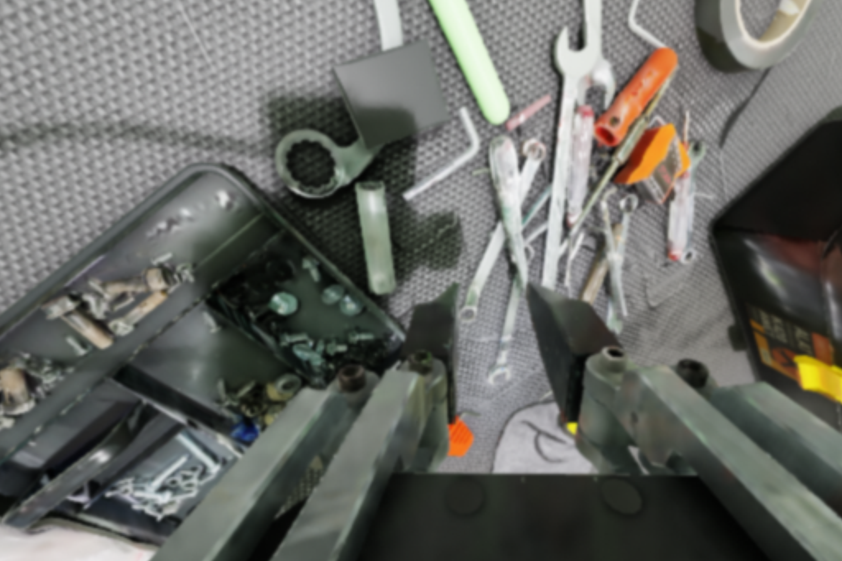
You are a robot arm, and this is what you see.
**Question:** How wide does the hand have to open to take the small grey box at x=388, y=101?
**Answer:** 56mm.

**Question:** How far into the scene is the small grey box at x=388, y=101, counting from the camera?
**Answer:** 191mm.

